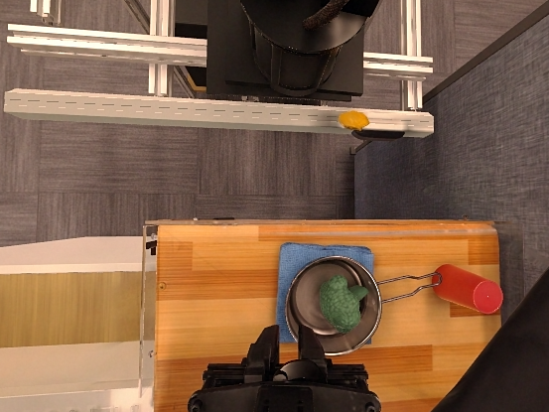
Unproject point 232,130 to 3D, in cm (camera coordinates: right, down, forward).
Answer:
(-14.2, -27.2, 87.5)

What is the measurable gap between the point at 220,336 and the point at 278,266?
94 millimetres

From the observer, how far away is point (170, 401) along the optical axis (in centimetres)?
25.8

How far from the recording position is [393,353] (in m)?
0.262

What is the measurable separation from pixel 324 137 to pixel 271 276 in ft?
2.381

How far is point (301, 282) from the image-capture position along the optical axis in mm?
254

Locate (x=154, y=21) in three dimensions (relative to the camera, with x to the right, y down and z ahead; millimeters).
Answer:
(-136, -214, 290)

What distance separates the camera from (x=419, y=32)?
0.965ft

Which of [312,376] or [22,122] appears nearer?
[312,376]

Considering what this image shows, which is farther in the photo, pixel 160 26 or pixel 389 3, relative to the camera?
pixel 389 3

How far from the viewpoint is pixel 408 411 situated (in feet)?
0.852

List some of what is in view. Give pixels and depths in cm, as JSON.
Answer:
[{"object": "green toy broccoli", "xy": [339, 300], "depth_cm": 21.2}, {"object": "red cup", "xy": [491, 297], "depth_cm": 21.2}, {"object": "white furniture panel", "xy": [26, 254], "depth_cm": 47.3}]

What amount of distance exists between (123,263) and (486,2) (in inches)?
60.66

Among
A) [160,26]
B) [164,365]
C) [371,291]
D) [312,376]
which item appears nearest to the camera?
[312,376]

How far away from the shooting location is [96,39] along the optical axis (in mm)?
273

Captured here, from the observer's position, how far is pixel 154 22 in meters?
0.290

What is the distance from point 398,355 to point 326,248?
15.1 centimetres

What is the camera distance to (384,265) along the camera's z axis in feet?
0.871
